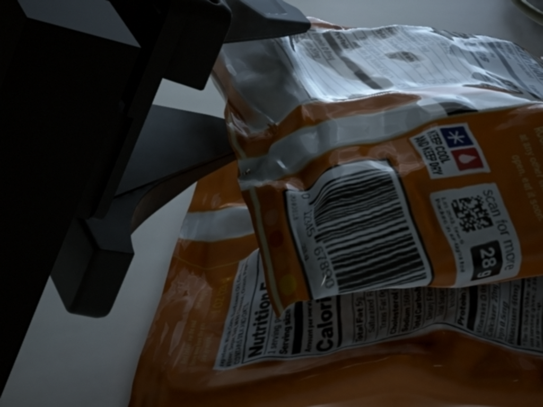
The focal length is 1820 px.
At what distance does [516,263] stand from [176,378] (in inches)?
4.20

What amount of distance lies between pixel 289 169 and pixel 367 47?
7.5 cm

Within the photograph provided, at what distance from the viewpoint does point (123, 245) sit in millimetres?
453

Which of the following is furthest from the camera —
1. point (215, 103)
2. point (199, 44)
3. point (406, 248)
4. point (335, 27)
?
point (215, 103)

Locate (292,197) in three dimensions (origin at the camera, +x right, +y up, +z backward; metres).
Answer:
(0.006, 0.001, -0.483)

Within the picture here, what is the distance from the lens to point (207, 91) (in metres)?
0.699

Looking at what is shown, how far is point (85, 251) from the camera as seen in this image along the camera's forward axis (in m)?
0.451

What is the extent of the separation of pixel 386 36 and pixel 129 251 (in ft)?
0.478

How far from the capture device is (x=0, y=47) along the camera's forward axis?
0.369 m

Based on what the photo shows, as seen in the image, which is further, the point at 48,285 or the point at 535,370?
the point at 48,285

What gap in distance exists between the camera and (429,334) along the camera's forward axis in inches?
20.04

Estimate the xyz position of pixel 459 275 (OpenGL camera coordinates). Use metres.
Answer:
(0.049, -0.019, -0.479)

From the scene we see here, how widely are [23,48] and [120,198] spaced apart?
0.121 meters

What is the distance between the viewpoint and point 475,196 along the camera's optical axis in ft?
1.590

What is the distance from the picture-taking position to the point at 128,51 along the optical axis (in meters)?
0.369

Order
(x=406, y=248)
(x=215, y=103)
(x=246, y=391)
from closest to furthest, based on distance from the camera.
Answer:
(x=406, y=248) → (x=246, y=391) → (x=215, y=103)

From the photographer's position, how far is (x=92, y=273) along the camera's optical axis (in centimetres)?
44.9

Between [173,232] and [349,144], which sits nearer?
[349,144]

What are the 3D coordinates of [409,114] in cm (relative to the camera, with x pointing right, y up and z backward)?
(3.8, 2.5, -50.4)

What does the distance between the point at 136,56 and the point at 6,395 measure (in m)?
0.194

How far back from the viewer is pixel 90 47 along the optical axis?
0.366m

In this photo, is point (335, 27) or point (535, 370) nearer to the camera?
point (535, 370)
